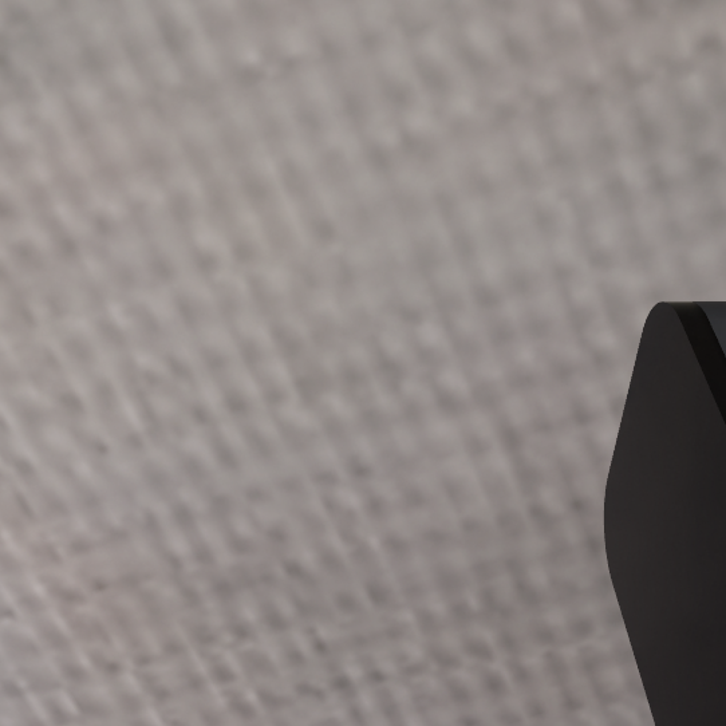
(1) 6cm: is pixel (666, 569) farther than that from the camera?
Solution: yes
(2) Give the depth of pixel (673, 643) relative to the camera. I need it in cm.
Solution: That's 8.3cm.
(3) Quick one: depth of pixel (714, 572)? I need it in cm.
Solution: It's 7.6cm away.
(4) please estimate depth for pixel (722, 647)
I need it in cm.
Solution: Somewhere near 7.5cm.
